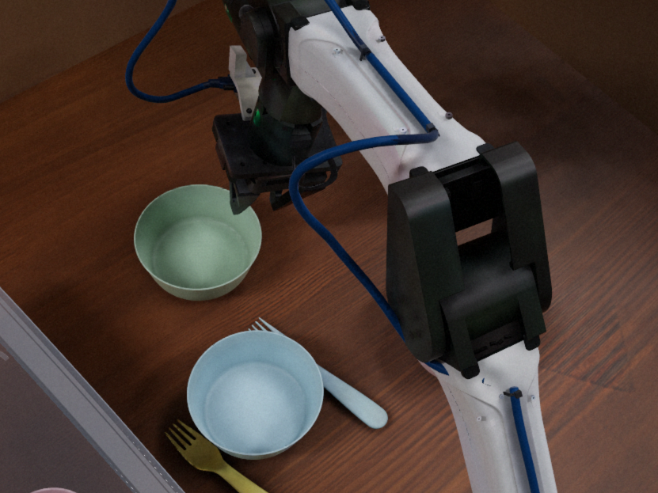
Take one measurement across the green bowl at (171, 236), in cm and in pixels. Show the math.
Actual size ≈ 12.2 cm
Edge pixels: (148, 204), (245, 276)
Apparent size = √((245 - 148)² + (276 - 204)²) = 121 px
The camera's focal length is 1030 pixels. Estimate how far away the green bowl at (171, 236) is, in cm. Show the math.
Distance = focal length · actual size / apparent size = 1030 · 12.2 / 121 = 103.9 cm
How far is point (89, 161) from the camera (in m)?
1.06
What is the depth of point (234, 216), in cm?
103.2
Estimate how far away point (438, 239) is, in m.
0.61
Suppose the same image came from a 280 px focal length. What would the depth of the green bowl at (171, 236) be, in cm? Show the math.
Distance = focal length · actual size / apparent size = 280 · 12.2 / 121 = 28.2 cm
